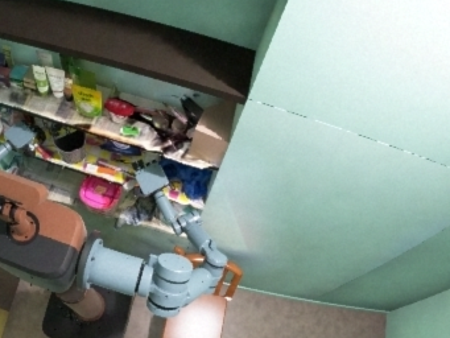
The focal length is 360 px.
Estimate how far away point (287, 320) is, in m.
2.348
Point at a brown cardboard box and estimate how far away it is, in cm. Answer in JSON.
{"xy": [210, 141], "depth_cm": 113.4}
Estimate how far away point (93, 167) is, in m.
1.436
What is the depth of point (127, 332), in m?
2.040
